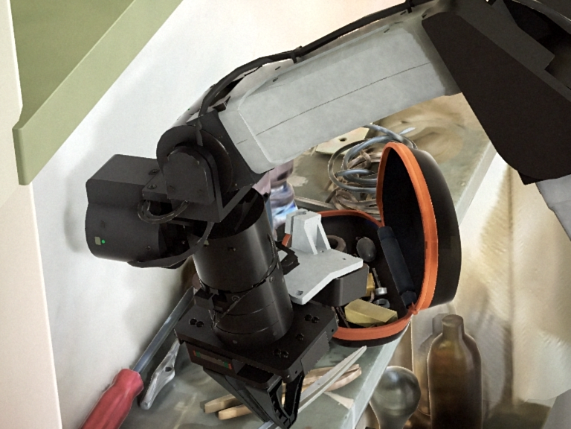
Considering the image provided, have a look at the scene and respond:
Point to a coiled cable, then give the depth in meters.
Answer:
[372, 179], 1.908 meters

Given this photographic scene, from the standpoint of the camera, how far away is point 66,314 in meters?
1.613

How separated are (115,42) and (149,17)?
0.047m

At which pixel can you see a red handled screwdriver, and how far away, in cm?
(115, 412), 166.9 cm

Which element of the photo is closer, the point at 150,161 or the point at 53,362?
the point at 53,362

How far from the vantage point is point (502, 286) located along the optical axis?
2.360 metres

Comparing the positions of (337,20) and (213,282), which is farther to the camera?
(337,20)

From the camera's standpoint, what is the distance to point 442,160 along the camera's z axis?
200.5cm

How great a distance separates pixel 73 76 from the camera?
3.650ft

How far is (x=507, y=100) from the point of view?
1.311 meters

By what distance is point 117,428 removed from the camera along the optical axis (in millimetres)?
1670

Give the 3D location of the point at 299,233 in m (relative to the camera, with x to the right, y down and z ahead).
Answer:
(0.010, 0.014, 1.612)

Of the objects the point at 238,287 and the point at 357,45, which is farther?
the point at 238,287

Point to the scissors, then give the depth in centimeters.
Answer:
[325,380], 166.4 centimeters

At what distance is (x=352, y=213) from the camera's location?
1.878 metres

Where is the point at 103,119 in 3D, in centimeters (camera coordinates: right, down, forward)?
(-13.3, -6.9, 162.8)

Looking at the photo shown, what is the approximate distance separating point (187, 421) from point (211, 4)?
34.9cm

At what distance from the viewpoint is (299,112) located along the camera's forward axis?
140.8cm

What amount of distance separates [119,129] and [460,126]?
49.0 centimetres

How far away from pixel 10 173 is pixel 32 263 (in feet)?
0.194

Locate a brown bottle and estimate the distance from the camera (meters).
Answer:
[450,354], 2.313 meters
